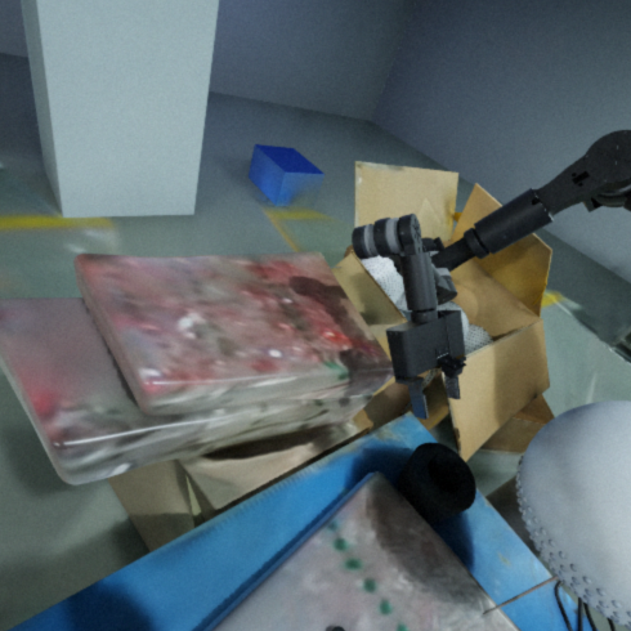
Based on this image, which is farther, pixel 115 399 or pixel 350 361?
pixel 350 361

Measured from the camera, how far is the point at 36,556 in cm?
96.1

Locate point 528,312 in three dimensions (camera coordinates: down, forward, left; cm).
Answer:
(-1.2, 133.7, -77.3)

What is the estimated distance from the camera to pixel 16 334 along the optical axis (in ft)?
1.868

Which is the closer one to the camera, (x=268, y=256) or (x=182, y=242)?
(x=268, y=256)

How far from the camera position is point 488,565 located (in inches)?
24.18

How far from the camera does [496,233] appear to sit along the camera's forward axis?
772 millimetres

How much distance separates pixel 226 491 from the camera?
24.42 inches

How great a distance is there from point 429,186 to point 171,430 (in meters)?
1.259

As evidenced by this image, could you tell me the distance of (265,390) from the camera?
2.011 ft

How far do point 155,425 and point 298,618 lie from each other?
0.315m

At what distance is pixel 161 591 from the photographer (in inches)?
18.25

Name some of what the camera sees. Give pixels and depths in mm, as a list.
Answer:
- mottled rectangular slab [162, 335]: 579 mm
- black cylinder [430, 465]: 671 mm
- black scissors [556, 589]: 615 mm

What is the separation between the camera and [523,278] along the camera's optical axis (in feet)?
4.264

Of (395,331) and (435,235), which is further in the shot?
(435,235)

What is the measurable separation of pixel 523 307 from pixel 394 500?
1.044 m

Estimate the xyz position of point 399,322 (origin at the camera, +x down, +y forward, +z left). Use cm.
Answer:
(1.9, 101.8, -23.4)

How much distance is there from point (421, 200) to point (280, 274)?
2.670 ft
